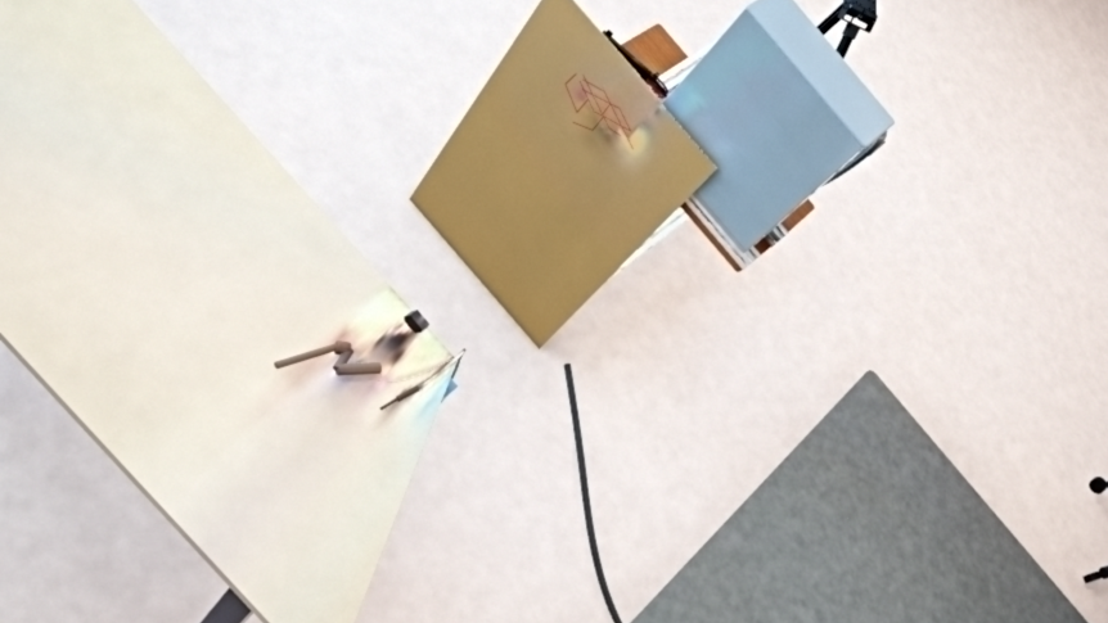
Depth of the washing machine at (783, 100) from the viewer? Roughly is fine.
2.6 m
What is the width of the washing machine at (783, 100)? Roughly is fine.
0.3 m
